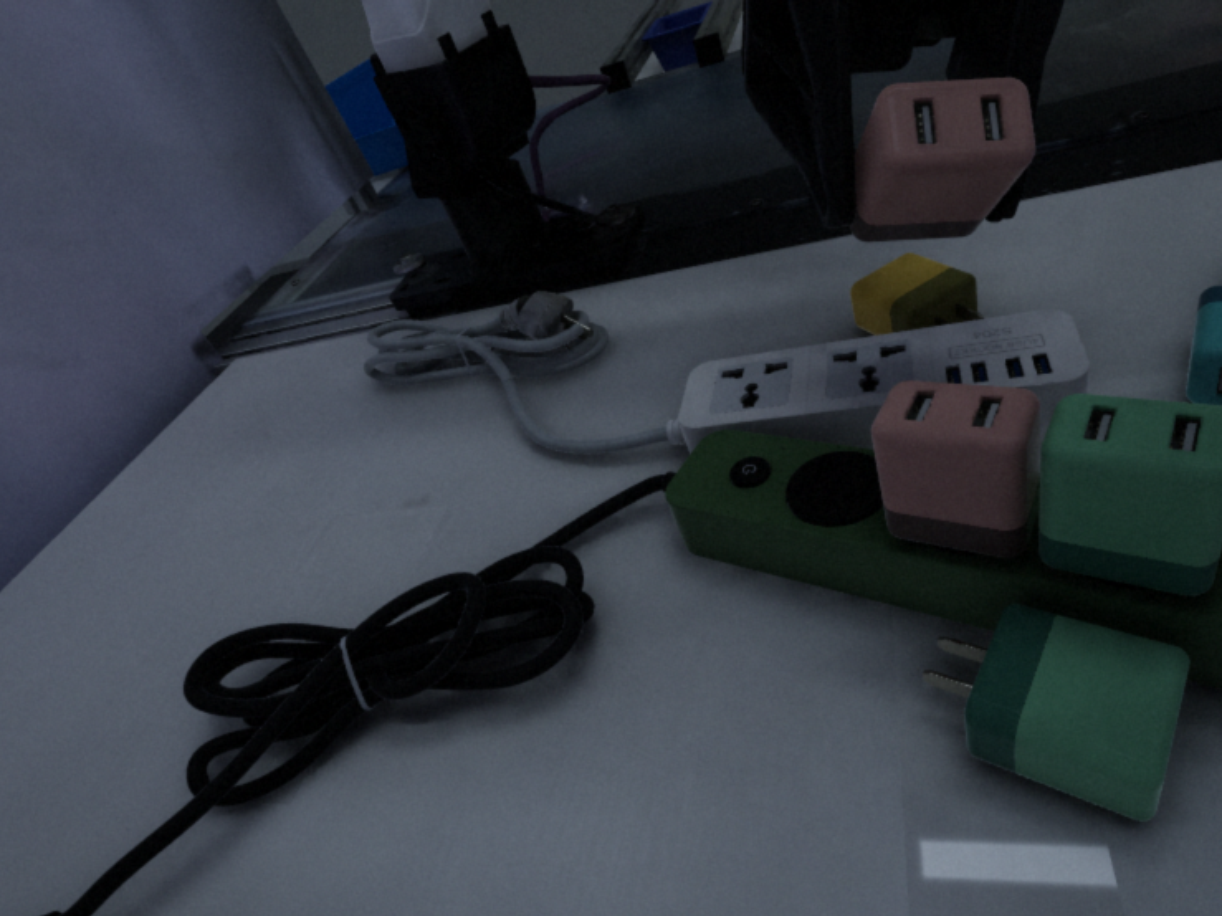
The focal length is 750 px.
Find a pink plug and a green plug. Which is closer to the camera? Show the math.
Pink plug: pixel (902, 177), depth ≈ 20.4 cm
Green plug: pixel (1112, 462), depth ≈ 18.0 cm
Comparison: 18.0 < 20.4
Closer to the camera: green plug
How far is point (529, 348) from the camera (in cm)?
42.9
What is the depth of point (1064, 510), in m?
0.196
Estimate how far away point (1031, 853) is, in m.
0.193
